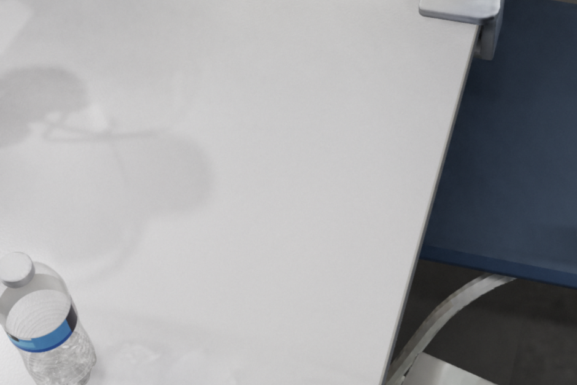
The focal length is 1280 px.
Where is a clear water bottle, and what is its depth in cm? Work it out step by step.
Pixel: (58, 341)
Edge pixels: (14, 346), (78, 313)
Size in the image = sqrt((78 - 14)^2 + (346 - 313)^2) = 72 px
Physical size ≈ 6.1 cm
Distance = focal length * physical size / size in the image = 1280 * 6.1 / 72 = 108.4 cm
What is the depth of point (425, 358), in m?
1.307
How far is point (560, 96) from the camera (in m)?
1.782
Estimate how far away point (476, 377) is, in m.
1.295
